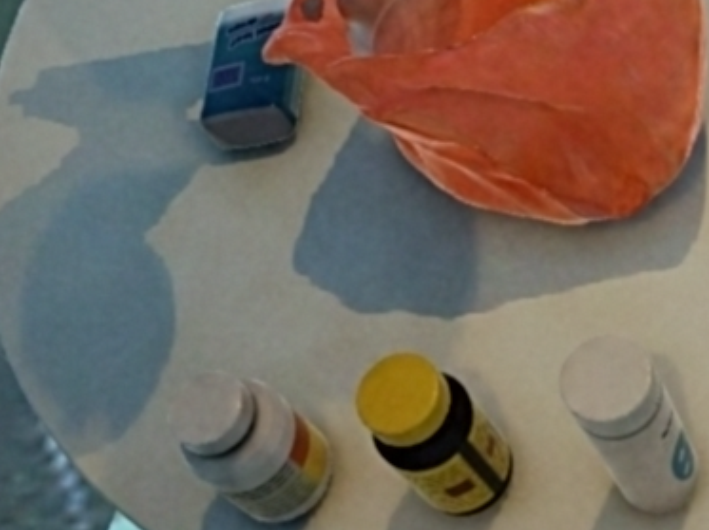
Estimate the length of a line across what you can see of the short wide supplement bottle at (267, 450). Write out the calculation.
Real span ≈ 5.5 cm
Endpoints: (228, 498), (298, 414)
Span in pixels = √((298 - 228)² + (498 - 414)²) = 109 px
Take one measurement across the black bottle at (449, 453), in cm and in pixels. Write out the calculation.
Real span ≈ 5.0 cm
Endpoints: (412, 486), (490, 419)
Span in pixels = √((490 - 412)² + (486 - 419)²) = 103 px
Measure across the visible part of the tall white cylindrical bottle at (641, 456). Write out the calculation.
Real span ≈ 4.0 cm
Endpoints: (611, 474), (685, 433)
Span in pixels = √((685 - 611)² + (474 - 433)²) = 85 px
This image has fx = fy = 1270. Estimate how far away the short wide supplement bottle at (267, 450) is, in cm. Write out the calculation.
Depth = focal length · real span / span in pixels = 1270 · 5.5 / 109 = 64.1 cm
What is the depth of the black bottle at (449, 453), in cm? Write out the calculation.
Depth = focal length · real span / span in pixels = 1270 · 5.0 / 103 = 61.7 cm
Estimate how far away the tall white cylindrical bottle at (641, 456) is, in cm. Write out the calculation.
Depth = focal length · real span / span in pixels = 1270 · 4.0 / 85 = 59.8 cm
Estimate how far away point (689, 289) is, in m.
0.685
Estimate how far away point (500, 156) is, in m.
0.664
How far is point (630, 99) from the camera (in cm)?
62.8
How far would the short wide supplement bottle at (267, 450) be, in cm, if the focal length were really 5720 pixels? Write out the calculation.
Depth = focal length · real span / span in pixels = 5720 · 5.5 / 109 = 288.6 cm
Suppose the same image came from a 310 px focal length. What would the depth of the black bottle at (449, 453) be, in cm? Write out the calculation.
Depth = focal length · real span / span in pixels = 310 · 5.0 / 103 = 15.0 cm
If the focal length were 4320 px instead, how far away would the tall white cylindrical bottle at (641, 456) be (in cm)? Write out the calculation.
Depth = focal length · real span / span in pixels = 4320 · 4.0 / 85 = 203.3 cm
